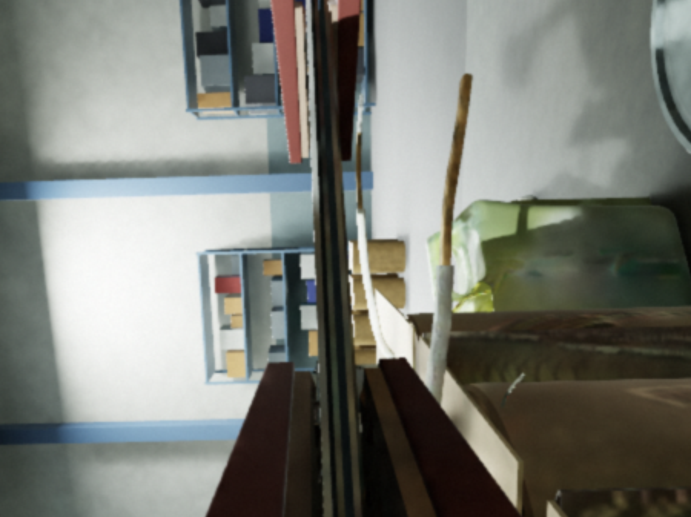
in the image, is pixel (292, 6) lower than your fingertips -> no
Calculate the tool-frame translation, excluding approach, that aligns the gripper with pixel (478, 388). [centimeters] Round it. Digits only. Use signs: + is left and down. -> [-10, 9]
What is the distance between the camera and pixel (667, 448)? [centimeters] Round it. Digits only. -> 28
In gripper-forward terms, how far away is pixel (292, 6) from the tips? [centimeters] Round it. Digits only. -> 9
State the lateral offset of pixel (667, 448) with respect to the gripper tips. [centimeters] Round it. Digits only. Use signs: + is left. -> -18
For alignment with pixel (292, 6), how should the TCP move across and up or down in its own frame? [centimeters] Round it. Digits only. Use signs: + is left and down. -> [1, -8]
